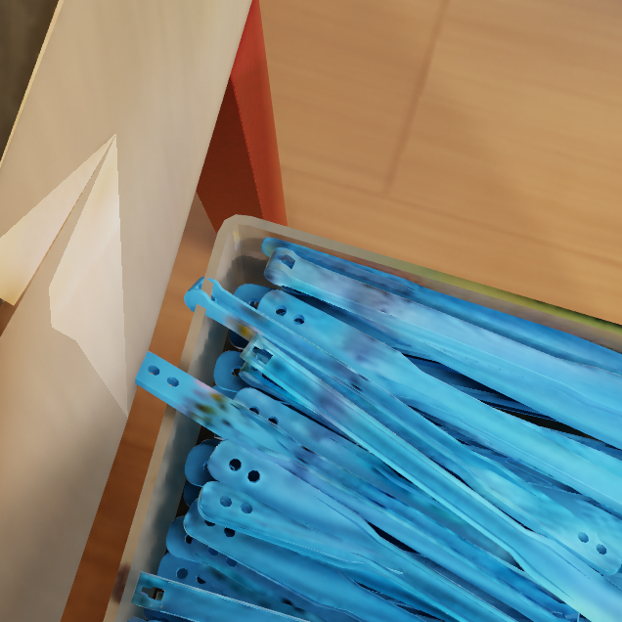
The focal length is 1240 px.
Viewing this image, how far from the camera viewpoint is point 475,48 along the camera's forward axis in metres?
0.815

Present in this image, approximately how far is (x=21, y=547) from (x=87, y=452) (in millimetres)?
44

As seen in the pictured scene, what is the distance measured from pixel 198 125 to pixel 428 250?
1.466 feet

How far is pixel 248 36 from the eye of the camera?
1.683 ft

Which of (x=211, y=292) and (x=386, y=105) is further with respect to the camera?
(x=386, y=105)

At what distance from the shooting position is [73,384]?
0.864 ft

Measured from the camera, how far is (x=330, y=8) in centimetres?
82.3

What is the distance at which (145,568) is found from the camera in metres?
0.359

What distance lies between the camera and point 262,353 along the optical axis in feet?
1.172

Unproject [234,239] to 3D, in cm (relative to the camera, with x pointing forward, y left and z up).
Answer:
(37.5, 2.3, 2.2)

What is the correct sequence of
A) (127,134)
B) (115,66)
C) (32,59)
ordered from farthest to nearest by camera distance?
1. (32,59)
2. (127,134)
3. (115,66)

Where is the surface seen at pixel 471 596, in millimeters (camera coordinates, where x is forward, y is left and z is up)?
(339, -44, -78)

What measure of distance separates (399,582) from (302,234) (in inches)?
4.10

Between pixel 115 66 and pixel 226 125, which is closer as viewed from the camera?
pixel 115 66

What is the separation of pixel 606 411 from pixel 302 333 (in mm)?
92

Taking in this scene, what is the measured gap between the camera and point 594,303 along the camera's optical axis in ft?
2.488

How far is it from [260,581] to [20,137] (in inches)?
7.74

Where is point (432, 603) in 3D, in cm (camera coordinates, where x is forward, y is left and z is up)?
(33.9, -3.3, -8.0)

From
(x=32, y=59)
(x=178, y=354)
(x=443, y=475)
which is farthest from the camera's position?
(x=178, y=354)

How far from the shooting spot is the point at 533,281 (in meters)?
0.763

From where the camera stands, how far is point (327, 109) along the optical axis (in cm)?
79.9

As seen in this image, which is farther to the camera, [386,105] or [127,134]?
[386,105]

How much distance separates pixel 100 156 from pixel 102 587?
0.507 m
